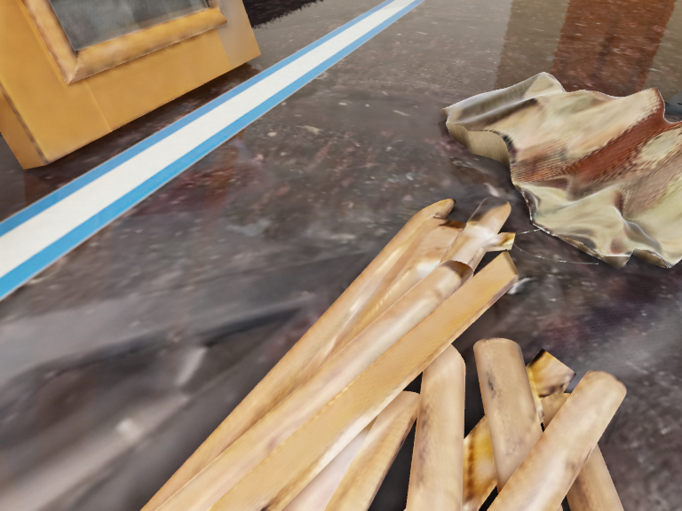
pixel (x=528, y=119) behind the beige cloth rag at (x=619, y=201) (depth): 63 mm
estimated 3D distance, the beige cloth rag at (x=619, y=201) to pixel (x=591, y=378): 188 mm
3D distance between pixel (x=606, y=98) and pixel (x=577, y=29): 549 mm
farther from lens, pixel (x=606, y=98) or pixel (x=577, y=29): pixel (x=577, y=29)
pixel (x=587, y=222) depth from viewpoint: 364 mm
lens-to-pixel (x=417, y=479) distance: 200 mm
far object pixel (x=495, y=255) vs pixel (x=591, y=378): pixel (x=495, y=255)
